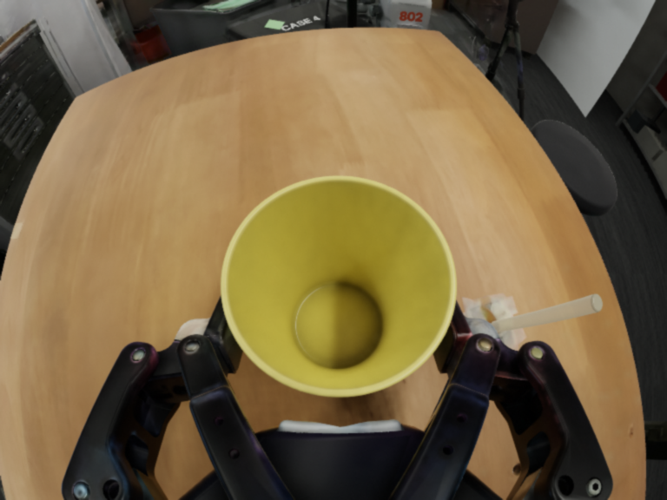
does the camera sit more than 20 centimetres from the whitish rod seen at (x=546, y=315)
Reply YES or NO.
NO
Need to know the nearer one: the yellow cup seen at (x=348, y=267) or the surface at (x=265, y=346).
the surface at (x=265, y=346)
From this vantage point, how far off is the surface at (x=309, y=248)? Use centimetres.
around 14.1 centimetres
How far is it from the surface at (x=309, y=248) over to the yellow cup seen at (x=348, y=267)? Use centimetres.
around 2.9 centimetres
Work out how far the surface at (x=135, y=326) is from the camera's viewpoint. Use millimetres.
around 162 millimetres
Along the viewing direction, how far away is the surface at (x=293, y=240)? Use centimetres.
around 12.9 centimetres
